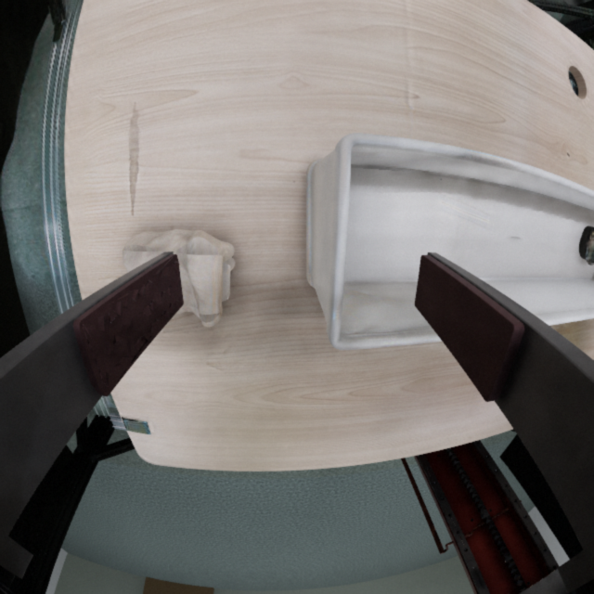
From the lens, the surface at 147,380 is about 0.267 m away.
Measured from the camera, the surface at 321,80 is 0.183 m away.
The surface at 330,337 sits 0.146 m from the camera.
From the viewpoint of this photo, the surface at 338,493 is 1.401 m away.
